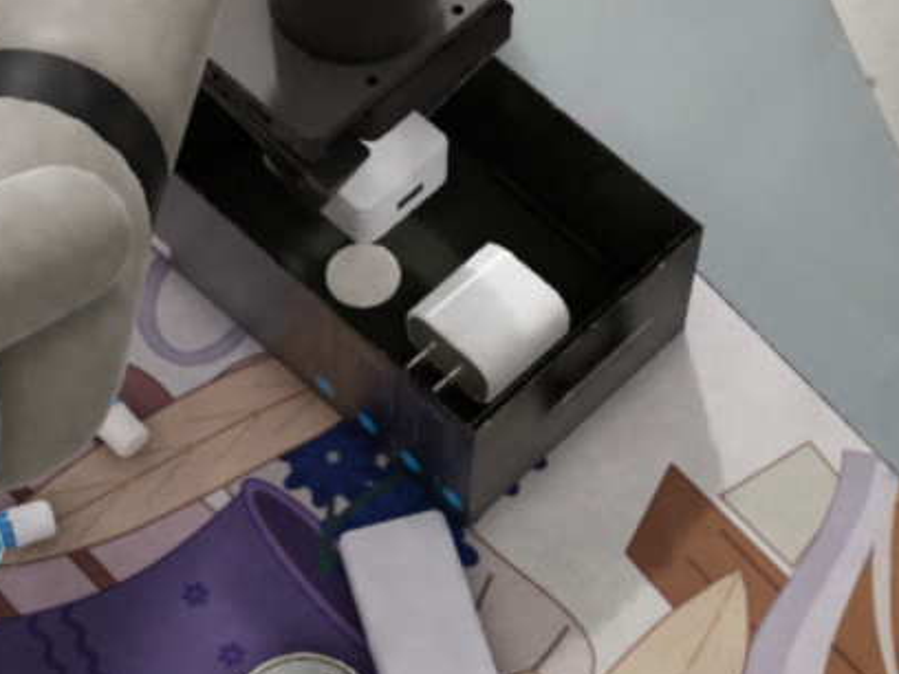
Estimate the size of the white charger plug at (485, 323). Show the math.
Physical size ≈ 4.9 cm
Endpoints: (438, 367), (537, 277)
Size in pixels = √((537 - 438)² + (367 - 277)²) = 134 px
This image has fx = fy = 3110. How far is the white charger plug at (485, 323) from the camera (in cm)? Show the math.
Depth = focal length × physical size / size in pixels = 3110 × 4.9 / 134 = 113.7 cm
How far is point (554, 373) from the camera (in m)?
1.06
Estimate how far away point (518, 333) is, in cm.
110.3
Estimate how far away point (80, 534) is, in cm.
108.6
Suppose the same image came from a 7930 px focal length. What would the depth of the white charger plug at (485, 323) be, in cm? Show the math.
Depth = focal length × physical size / size in pixels = 7930 × 4.9 / 134 = 290.0 cm
